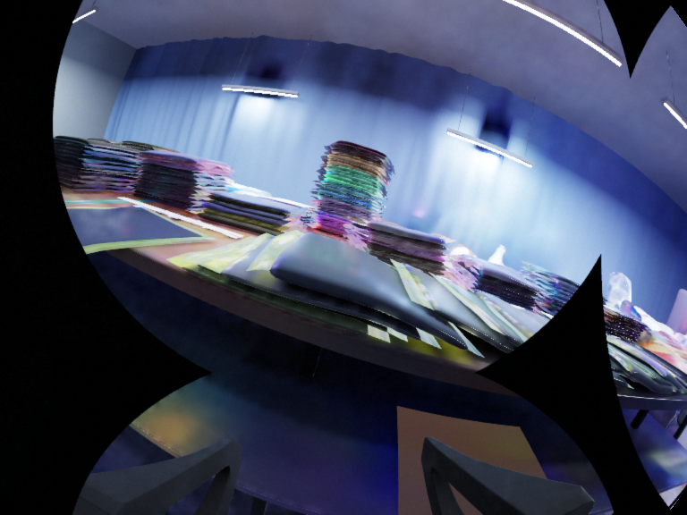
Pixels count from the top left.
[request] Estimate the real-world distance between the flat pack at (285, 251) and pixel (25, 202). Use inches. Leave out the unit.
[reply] 14.5
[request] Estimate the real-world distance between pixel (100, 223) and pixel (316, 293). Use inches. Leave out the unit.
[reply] 16.7
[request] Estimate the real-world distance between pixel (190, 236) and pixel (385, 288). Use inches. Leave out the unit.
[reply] 15.4
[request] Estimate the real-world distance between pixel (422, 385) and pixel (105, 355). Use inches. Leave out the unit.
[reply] 32.8
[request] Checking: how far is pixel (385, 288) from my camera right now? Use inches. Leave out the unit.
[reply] 13.9
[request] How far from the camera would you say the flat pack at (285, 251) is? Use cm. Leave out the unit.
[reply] 37.4
